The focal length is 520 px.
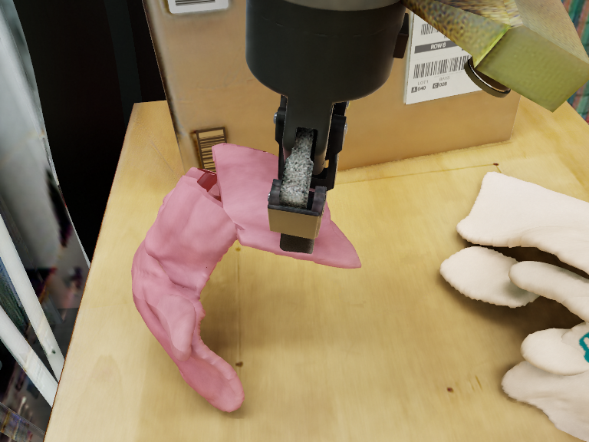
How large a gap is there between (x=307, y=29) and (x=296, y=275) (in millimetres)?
317

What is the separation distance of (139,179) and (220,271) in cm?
19.4

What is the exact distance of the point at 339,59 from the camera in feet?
0.74

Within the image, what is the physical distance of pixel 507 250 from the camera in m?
0.51

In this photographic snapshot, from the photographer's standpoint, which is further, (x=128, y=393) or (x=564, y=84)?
(x=128, y=393)

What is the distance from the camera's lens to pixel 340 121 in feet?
0.88

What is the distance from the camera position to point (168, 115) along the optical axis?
2.433ft

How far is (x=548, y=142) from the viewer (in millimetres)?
638

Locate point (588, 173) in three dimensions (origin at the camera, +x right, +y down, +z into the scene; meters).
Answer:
(0.332, -0.054, 0.590)

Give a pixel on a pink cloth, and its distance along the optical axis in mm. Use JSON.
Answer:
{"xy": [210, 202], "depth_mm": 349}

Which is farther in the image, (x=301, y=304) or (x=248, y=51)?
(x=301, y=304)

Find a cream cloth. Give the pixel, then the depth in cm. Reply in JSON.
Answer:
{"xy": [561, 356], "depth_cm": 37.3}

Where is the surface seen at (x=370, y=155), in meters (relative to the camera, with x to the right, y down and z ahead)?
(0.089, -0.077, 0.613)

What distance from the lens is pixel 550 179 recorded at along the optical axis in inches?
23.08

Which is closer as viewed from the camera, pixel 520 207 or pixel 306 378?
pixel 306 378

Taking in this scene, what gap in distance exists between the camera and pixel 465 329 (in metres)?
0.45

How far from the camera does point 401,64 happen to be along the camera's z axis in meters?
0.54

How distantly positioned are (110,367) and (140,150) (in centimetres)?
32.5

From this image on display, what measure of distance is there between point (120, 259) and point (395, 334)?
28.4 centimetres
